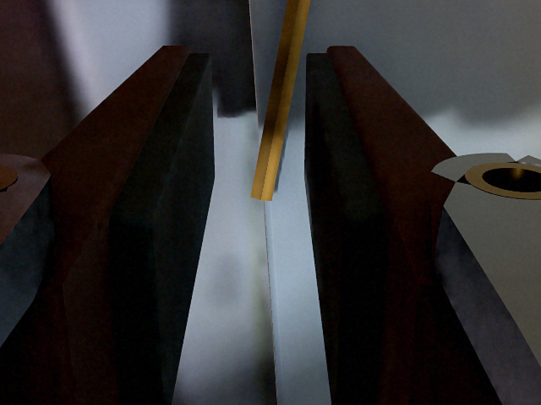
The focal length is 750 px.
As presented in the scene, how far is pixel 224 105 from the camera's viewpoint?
0.14 m

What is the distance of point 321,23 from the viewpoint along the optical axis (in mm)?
124

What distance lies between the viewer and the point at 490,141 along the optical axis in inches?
5.05

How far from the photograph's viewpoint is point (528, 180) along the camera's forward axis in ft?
0.15

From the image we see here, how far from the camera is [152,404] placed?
2.33 inches

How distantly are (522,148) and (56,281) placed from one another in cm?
10.4

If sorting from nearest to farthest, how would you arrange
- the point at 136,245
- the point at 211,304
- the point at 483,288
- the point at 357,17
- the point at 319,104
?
the point at 483,288 → the point at 136,245 → the point at 319,104 → the point at 357,17 → the point at 211,304

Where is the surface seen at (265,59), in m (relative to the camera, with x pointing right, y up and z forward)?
(-0.001, 0.024, 0.126)

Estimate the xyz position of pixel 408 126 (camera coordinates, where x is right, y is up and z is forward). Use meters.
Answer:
(0.013, 0.007, 0.071)

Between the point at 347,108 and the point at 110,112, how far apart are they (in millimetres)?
25

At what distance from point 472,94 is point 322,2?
3.0cm

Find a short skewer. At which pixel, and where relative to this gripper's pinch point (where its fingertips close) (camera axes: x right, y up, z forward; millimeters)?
[281, 104], offset (3, 4, 13)

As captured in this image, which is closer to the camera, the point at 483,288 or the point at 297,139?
the point at 483,288

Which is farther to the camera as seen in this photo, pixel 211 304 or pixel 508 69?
pixel 211 304

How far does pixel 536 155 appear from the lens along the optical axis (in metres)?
0.13

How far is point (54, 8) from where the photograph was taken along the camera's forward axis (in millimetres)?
135

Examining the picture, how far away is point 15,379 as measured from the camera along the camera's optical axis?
1.68 inches

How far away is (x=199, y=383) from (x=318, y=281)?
0.08 metres
